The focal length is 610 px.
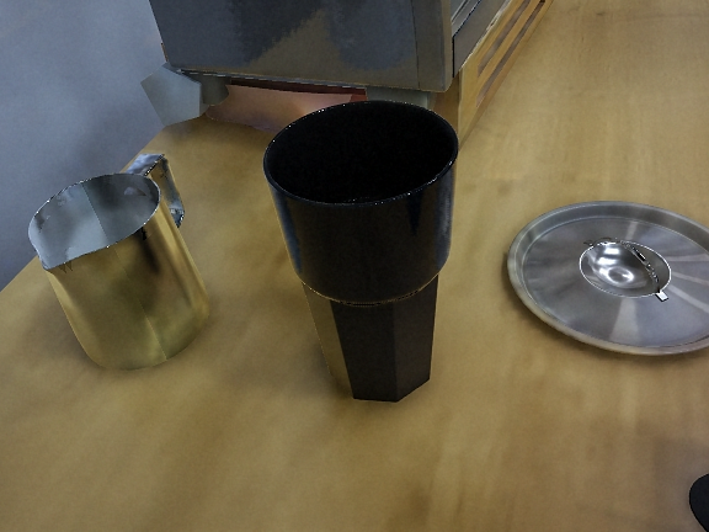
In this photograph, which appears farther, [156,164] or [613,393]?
[156,164]

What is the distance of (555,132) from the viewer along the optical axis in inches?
18.33

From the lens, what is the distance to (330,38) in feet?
1.29

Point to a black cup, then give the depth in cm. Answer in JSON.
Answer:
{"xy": [393, 223], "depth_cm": 21.5}

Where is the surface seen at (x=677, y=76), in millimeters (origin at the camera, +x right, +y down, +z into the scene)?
(256, -150, 507)

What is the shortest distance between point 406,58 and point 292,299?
166 millimetres

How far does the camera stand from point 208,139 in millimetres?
514

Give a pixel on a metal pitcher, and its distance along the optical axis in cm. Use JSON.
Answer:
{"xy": [99, 261], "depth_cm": 28.4}

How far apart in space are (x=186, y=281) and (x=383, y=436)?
13.3 cm

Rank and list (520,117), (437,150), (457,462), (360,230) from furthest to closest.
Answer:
(520,117) → (457,462) → (437,150) → (360,230)

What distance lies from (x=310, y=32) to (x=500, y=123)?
170 millimetres

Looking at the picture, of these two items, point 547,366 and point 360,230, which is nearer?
point 360,230

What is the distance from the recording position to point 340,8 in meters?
0.38

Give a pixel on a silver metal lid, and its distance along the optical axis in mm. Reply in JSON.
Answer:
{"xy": [596, 280], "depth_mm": 346}

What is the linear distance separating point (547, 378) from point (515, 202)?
0.466 feet

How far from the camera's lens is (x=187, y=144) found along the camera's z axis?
0.51 meters

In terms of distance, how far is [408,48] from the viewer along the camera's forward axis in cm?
37.8

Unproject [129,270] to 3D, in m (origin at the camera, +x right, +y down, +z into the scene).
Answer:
(-0.111, 0.002, 0.294)

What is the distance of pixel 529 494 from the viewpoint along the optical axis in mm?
263

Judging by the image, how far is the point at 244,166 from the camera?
1.561 feet
